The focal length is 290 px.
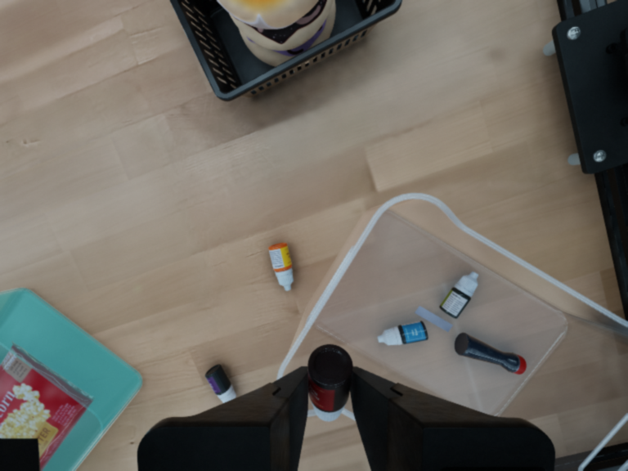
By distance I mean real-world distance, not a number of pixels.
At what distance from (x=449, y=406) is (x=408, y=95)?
0.261m

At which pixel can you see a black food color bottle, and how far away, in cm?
(450,302), 27.0 cm

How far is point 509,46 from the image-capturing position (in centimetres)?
25.1

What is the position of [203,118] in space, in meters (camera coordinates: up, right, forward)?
(0.113, -0.107, 0.276)

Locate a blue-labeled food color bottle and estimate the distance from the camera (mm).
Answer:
(412, 334), 275 mm

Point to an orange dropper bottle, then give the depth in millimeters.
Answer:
(281, 259), 273 millimeters

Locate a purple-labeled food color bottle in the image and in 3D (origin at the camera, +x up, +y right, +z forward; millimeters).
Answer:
[218, 385], at (-157, -100, 298)

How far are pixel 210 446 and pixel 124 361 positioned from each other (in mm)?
336

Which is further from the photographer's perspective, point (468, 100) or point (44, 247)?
point (44, 247)

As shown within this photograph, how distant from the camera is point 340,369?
0.383 feet

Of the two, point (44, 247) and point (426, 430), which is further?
point (44, 247)

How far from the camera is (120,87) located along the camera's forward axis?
10.88 inches

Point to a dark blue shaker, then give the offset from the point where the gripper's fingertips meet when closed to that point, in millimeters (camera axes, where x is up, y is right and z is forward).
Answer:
(506, 360), offset (-56, 178, 141)

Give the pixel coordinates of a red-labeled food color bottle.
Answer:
[325,369]

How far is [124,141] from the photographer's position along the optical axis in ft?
0.932

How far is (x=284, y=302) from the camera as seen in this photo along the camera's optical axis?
0.300 m

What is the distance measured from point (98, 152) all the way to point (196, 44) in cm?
15.9

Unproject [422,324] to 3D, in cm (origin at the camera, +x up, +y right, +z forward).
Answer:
(-8.6, 10.6, 27.8)

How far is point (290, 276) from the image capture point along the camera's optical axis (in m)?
0.280

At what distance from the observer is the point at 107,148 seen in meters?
0.286

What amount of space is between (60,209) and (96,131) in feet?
0.303

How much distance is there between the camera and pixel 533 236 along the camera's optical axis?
27.4cm

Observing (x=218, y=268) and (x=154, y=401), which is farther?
(x=154, y=401)
